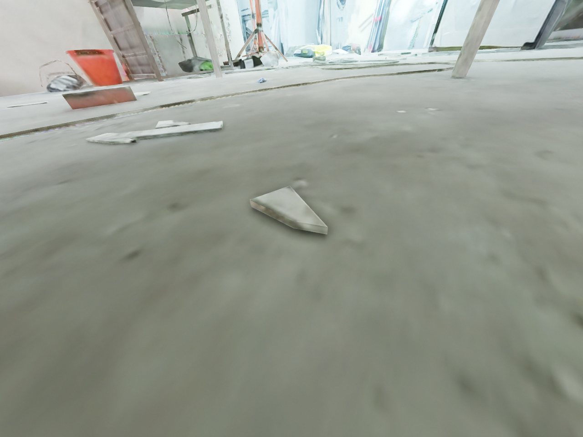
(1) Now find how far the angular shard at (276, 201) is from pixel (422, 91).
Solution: 572 mm.
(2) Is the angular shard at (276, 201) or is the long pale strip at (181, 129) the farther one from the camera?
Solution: The long pale strip.
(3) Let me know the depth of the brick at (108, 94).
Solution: 635 mm.
